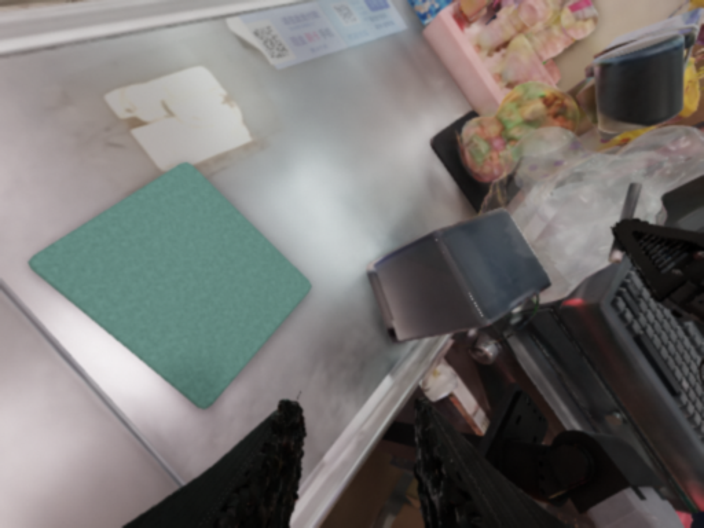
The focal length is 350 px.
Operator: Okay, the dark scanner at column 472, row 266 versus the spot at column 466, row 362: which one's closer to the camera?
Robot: dark scanner at column 472, row 266
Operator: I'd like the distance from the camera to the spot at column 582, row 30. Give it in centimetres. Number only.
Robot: 60.1
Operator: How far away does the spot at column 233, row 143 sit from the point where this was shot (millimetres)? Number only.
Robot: 389
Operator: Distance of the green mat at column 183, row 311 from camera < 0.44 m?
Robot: yes
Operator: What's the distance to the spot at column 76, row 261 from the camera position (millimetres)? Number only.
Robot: 283
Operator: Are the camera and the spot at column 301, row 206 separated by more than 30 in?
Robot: no
